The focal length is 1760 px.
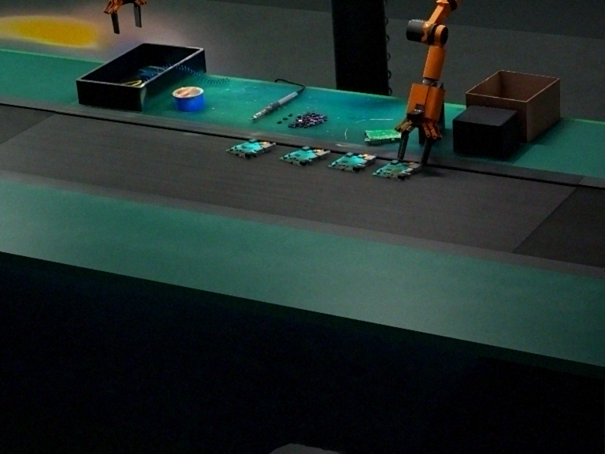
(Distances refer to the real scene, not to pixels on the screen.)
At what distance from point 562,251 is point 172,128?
1.350 meters

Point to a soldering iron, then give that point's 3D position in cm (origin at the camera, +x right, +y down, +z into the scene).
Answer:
(272, 107), at (-8.5, -33.6, 494.0)

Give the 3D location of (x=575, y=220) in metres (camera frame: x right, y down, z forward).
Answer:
(0.645, -0.016, 4.149)

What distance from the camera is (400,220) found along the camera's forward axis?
13.843ft

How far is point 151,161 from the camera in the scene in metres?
4.683

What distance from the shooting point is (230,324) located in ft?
17.144

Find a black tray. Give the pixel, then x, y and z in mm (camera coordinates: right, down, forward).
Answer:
(122, 69), at (-543, -474, 5297)

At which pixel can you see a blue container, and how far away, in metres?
(188,102), 4.992 metres

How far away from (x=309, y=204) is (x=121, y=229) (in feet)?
1.538

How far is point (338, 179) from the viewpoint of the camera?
4483 mm

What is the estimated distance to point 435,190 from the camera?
437.3 centimetres

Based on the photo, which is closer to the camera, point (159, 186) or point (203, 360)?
point (159, 186)

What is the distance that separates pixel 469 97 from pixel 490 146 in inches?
7.77

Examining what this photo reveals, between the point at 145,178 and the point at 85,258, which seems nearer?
the point at 85,258

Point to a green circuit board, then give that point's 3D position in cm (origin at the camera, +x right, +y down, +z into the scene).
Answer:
(299, 155), at (-0.7, -18.8, 464.0)

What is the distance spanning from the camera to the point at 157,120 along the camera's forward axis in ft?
16.266

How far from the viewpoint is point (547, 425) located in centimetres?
457.0

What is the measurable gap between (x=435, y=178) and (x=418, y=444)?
690mm

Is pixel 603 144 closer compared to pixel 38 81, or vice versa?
pixel 603 144

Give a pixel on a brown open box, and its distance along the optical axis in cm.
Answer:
(540, 94), 461.8 cm

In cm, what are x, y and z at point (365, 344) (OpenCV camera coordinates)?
(18.0, 33.7, 505.2)

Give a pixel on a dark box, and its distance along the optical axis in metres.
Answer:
(491, 137), 4.504 metres

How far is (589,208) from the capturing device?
13.801 feet
